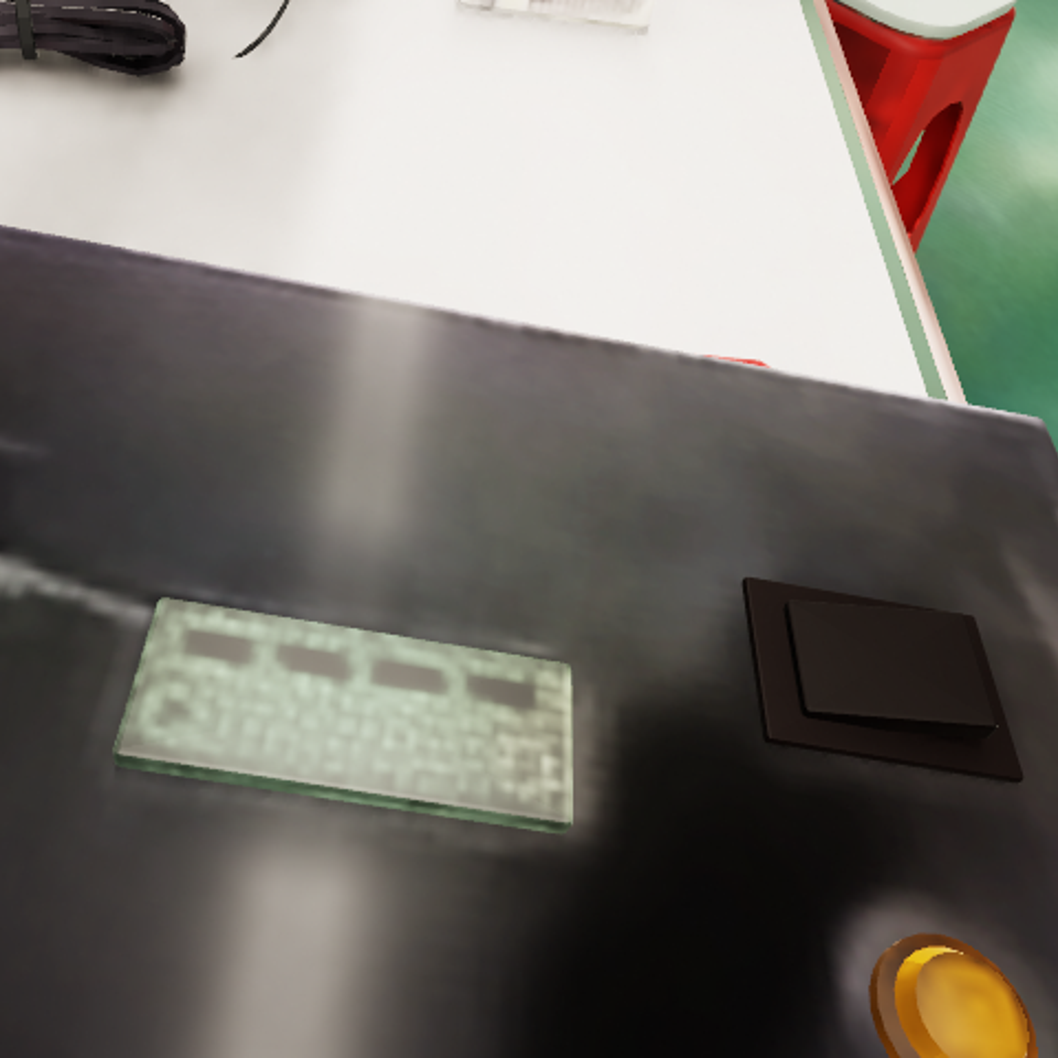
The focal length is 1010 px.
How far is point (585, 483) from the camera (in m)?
0.136
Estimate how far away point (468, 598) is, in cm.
12.1
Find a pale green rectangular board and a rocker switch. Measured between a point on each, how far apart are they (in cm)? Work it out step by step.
Pale green rectangular board: at (424, 732), depth ≈ 10.6 cm
Rocker switch: at (871, 677), depth ≈ 11.8 cm
Gap across the image ≈ 5.3 cm
Depth gap = 11.8 − 10.6 = 1.2 cm
Total distance = √(gap across the image² + depth gap²) = √(5.3² + 1.2²) = 5.4 cm
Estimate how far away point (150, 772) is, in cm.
10.2
